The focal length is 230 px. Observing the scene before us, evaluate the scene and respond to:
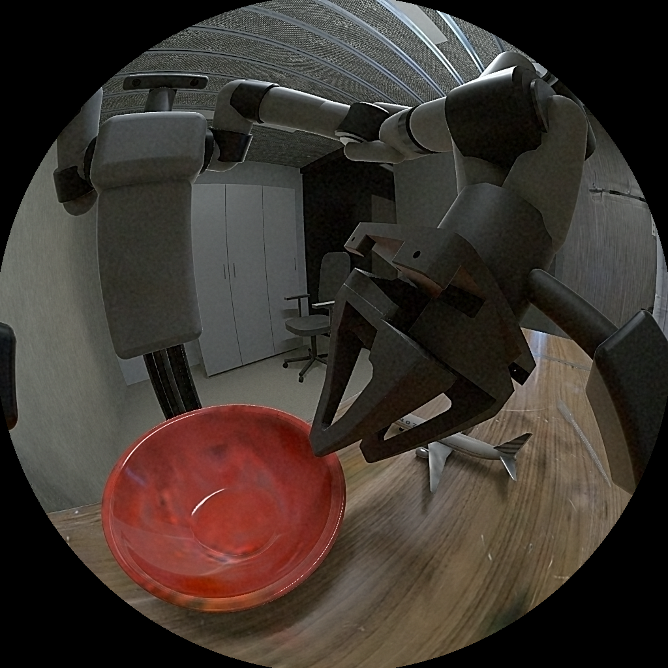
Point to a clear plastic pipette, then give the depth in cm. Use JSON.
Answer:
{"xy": [569, 416], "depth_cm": 17.0}

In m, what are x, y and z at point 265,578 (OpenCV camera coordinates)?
(-0.033, 0.117, 0.064)

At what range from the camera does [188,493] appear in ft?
0.426

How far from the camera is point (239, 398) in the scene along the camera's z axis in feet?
5.908

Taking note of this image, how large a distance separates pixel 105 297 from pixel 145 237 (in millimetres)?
110

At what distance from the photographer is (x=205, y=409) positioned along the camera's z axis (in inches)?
6.85

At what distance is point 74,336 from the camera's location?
2.731 feet

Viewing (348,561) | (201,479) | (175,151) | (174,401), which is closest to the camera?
(348,561)

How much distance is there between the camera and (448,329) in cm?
6.0

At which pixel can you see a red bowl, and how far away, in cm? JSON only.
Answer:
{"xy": [210, 511], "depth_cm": 12.5}

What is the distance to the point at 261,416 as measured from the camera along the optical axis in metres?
0.176

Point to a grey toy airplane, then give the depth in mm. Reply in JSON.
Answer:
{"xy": [512, 447], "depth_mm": 139}

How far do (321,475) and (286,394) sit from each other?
1829mm

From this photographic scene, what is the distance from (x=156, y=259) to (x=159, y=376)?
0.886 ft

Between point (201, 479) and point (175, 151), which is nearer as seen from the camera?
point (201, 479)

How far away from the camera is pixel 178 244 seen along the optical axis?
29.3 cm

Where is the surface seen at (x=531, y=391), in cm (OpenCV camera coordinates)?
(29.2, 8.5, 25.1)

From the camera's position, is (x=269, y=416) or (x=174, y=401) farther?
(x=174, y=401)

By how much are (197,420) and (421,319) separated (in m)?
0.189

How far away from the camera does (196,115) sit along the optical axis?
0.212m
